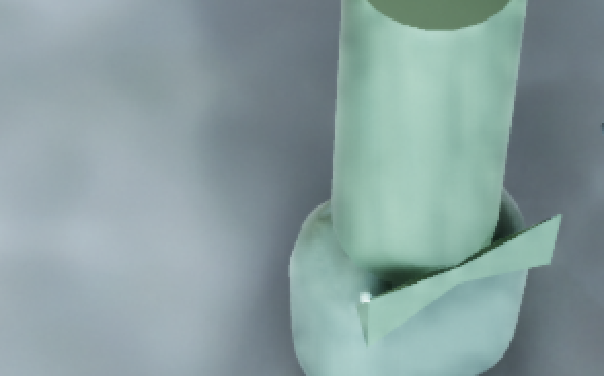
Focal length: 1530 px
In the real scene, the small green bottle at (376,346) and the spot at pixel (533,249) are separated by 2.3 cm, point to point.
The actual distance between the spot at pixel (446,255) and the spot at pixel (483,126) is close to 2.4 cm.
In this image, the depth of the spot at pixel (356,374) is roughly 19.8 cm.
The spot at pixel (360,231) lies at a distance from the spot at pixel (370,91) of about 2.7 cm.
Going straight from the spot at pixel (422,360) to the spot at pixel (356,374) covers 0.9 cm.
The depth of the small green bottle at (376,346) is 19.2 cm.
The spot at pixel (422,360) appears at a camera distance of 20.0 cm.
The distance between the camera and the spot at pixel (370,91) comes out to 15.8 cm.
